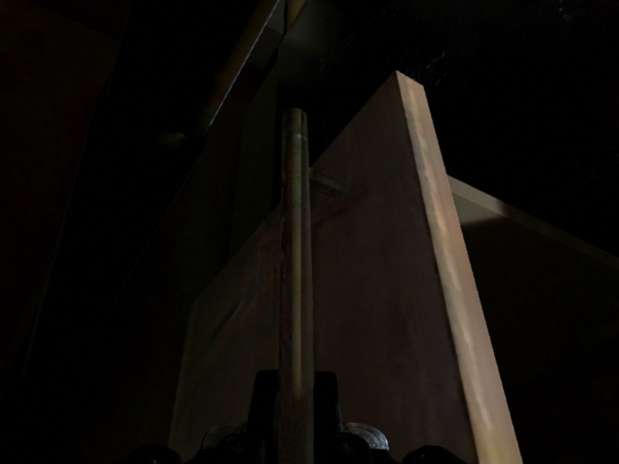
(1) Is point (421, 419) more than 6 cm from where the picture was taken?
Solution: yes
(2) What depth would a depth sensor at the camera report for point (606, 31) in cm?
Solution: ~29.1 cm
(3) Identify whichever of point (344, 146) and point (528, 283) lies farther from the camera.
Solution: point (528, 283)
(4) Please compute the straight-line distance between point (528, 283) and point (462, 78). Give it in cm.
Solution: ~20.8 cm
(5) Which has the lower depth value, point (574, 66) or point (462, 78)?
Solution: point (574, 66)
(6) Estimate how far from the lens point (489, 377) is. Give it in cm.
Solution: ~12.7 cm
(7) Calculate the distance from point (344, 146) to point (606, 31). Give it in cm.
Solution: ~21.2 cm
(8) If I drew a straight line from point (489, 377) to point (421, 419), how long would it be in cm?
Solution: ~2.4 cm
